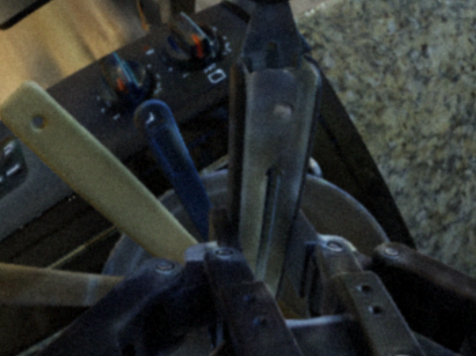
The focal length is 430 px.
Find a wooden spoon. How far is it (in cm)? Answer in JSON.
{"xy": [49, 142], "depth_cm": 18.8}
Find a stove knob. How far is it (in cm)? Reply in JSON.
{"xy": [183, 45], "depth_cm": 37.2}
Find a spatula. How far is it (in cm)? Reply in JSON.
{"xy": [183, 176], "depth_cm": 22.4}
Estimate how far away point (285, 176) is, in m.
0.13
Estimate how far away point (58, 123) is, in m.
0.19
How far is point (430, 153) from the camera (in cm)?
38.6
